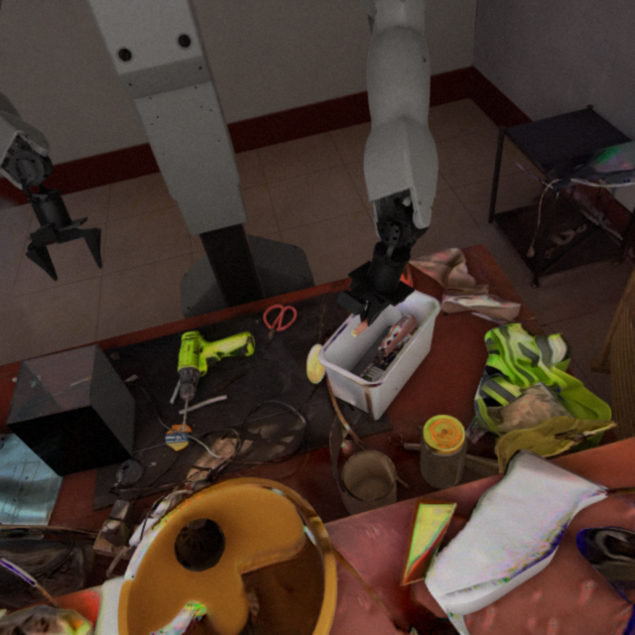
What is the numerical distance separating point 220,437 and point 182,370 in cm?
17.6

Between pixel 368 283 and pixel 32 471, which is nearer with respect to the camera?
pixel 368 283

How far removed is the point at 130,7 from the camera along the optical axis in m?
1.007

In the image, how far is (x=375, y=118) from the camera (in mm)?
882

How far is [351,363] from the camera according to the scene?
113.6 centimetres

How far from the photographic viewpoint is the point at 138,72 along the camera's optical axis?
109.4cm

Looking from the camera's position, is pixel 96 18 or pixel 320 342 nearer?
pixel 96 18

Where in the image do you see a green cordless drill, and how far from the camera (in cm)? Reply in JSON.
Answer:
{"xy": [194, 345], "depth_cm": 121.3}

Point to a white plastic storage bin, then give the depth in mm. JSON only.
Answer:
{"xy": [406, 362], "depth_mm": 1058}

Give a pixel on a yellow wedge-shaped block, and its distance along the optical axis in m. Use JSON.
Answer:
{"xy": [439, 516], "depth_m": 0.700}

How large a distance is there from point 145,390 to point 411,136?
0.779 metres

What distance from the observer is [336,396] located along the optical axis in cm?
110.4

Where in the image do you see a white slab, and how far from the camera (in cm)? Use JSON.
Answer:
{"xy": [506, 542], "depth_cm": 64.9}

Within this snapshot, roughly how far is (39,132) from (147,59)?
263 millimetres

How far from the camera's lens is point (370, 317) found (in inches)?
38.51

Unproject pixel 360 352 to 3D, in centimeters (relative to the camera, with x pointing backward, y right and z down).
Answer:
(-115.2, 9.2, 7.5)

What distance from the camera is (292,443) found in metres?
1.068

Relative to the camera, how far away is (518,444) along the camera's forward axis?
2.746 ft

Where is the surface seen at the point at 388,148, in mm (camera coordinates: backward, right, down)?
(-849, 112, -267)

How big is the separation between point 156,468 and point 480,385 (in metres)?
0.663

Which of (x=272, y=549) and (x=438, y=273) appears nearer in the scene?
(x=272, y=549)
